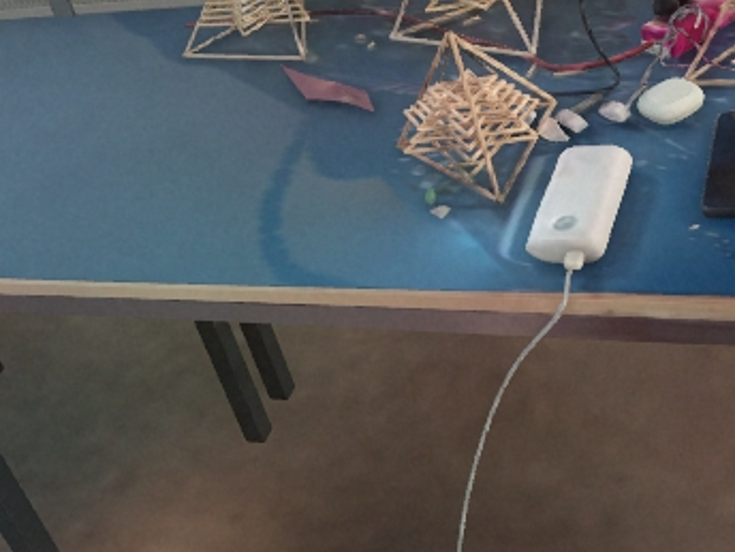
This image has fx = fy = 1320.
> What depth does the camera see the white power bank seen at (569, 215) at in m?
1.18 m
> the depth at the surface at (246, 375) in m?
2.31 m
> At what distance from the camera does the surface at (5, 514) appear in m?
1.75 m
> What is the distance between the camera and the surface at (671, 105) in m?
1.29 m
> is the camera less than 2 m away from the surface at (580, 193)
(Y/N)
Y
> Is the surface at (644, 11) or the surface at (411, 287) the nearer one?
the surface at (411, 287)
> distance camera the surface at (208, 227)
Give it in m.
1.38 m
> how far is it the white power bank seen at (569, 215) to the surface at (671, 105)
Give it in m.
0.20 m
